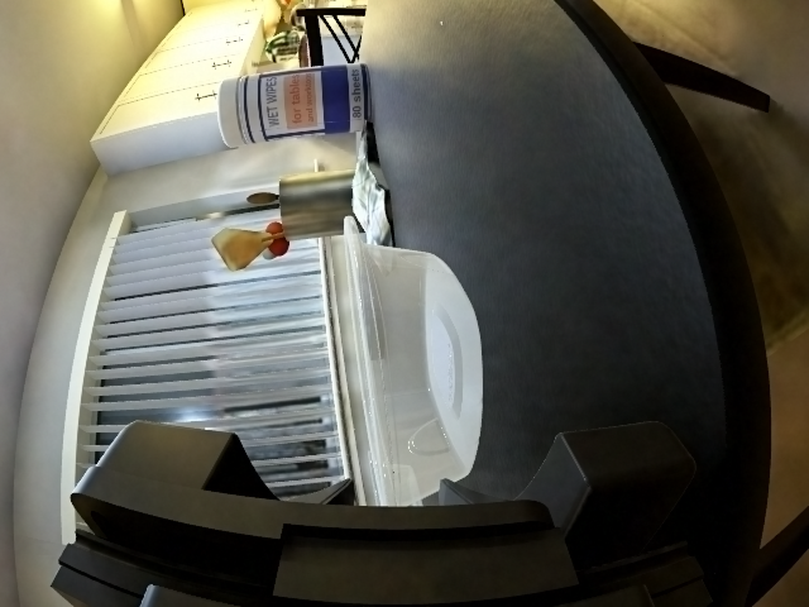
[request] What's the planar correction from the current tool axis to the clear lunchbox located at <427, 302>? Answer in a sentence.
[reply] It's 1.5 centimeters right and 6.0 centimeters up in the gripper's frame.
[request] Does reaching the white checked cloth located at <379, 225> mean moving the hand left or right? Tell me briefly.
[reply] Hmm, left.
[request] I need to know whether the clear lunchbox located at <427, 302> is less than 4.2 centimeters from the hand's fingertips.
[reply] No
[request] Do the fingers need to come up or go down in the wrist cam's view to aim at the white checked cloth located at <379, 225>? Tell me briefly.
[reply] Up from the camera's view.
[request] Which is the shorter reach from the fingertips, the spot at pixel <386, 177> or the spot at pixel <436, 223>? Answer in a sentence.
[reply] The spot at pixel <436, 223> sits closer.
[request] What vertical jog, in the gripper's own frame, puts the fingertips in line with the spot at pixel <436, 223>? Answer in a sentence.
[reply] The up/down offset of the spot at pixel <436, 223> from the tool axis, in the end effector's frame, is 8.0 centimeters up.
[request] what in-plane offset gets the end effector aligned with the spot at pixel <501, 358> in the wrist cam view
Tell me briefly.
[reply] 4.4 centimeters right and 4.5 centimeters up.
